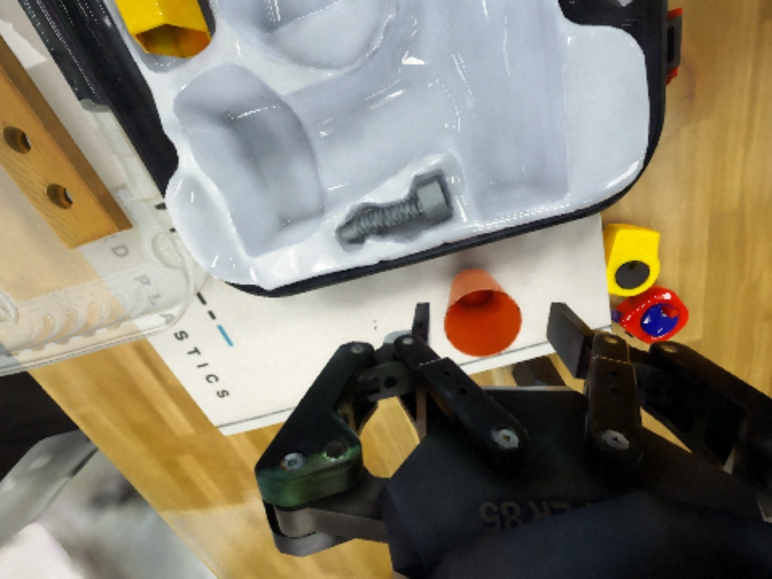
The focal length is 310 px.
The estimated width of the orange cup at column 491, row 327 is 4.5 cm.
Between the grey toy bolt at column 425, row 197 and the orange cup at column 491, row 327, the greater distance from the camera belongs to the orange cup.
